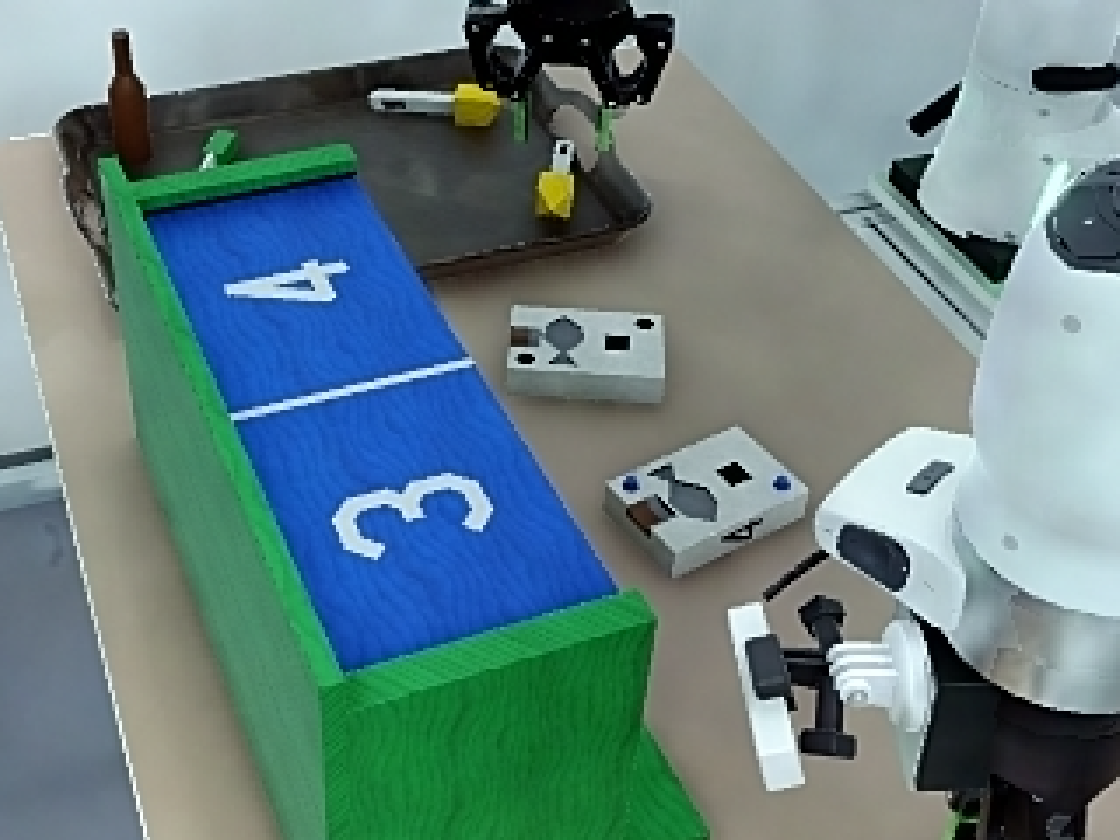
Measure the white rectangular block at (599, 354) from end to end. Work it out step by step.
Actual span ≈ 9.9 cm
Opposite edges: (511, 349), (664, 359)
Span in the image = √((664 - 511)² + (359 - 349)²) = 153 px
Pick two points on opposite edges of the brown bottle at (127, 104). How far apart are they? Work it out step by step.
Actual span ≈ 10.7 cm
Opposite edges: (119, 28), (135, 164)
Span in the image = √((135 - 119)² + (164 - 28)²) = 137 px
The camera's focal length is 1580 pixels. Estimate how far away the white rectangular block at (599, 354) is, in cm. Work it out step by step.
Depth = focal length × actual span / span in the image = 1580 × 9.9 / 153 = 102.2 cm
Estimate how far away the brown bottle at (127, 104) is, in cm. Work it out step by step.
Depth = focal length × actual span / span in the image = 1580 × 10.7 / 137 = 123.4 cm
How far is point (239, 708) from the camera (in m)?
0.801
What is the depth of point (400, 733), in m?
0.611
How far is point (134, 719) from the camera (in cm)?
80.9
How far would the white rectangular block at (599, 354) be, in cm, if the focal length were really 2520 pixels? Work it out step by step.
Depth = focal length × actual span / span in the image = 2520 × 9.9 / 153 = 163.1 cm
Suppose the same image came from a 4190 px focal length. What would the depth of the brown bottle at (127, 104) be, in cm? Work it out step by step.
Depth = focal length × actual span / span in the image = 4190 × 10.7 / 137 = 327.2 cm
